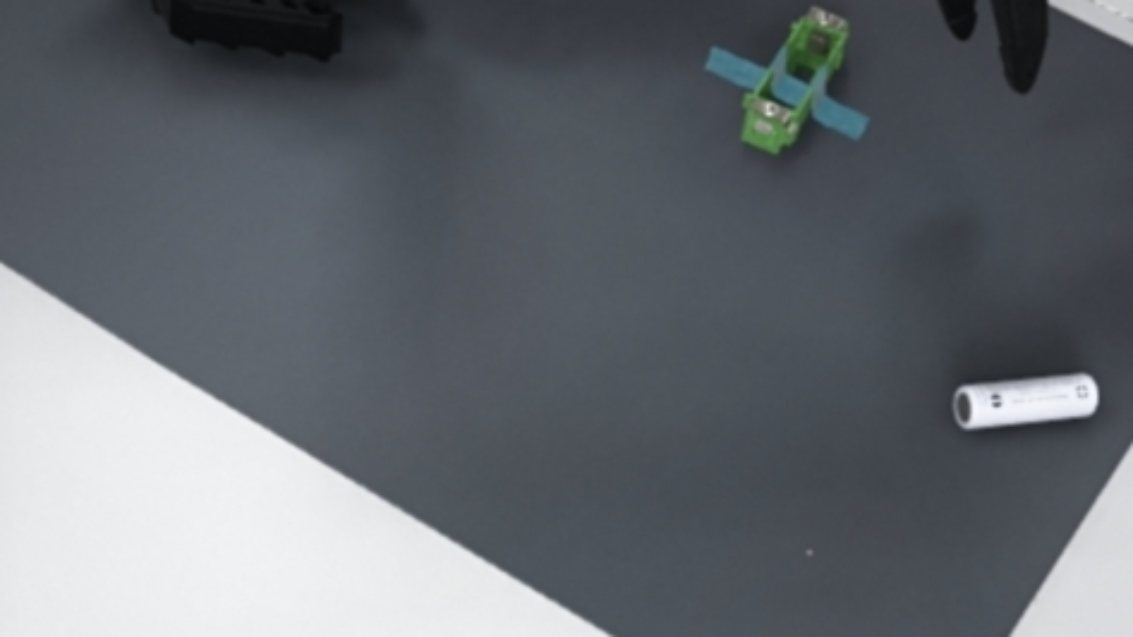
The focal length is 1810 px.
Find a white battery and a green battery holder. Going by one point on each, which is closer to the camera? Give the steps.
White battery: pixel (1059, 403), depth ~ 61.8 cm
Green battery holder: pixel (820, 46), depth ~ 72.8 cm
Depths: 61.8 < 72.8
Closer: white battery
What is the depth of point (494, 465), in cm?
56.0
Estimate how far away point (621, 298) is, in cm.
62.0
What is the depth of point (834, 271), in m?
0.654
